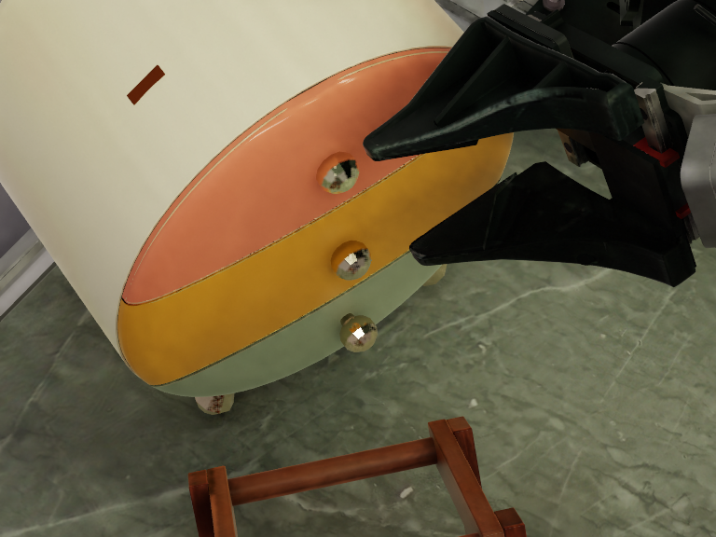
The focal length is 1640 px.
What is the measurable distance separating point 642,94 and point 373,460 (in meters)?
0.212

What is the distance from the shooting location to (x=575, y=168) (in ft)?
3.358

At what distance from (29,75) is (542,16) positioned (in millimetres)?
259

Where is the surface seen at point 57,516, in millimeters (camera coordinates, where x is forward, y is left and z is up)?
(913, 168, -139)

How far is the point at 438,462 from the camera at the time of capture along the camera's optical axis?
29.53 inches

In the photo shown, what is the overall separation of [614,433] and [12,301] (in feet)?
1.226

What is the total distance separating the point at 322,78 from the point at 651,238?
166mm

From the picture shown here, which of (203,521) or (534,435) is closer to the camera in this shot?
(203,521)

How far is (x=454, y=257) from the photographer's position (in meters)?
0.735

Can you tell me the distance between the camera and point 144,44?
77.0 centimetres

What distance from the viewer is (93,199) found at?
77.9 cm

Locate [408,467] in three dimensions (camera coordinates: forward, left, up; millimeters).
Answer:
(752, -23, -91)

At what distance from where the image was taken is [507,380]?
3.112 ft

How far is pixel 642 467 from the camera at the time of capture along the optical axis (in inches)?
36.14

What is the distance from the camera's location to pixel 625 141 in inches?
26.98

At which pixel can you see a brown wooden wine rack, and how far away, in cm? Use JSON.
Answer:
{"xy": [459, 442], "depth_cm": 74.7}

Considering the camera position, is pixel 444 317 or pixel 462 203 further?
pixel 444 317

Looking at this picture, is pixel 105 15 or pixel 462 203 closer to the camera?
pixel 105 15
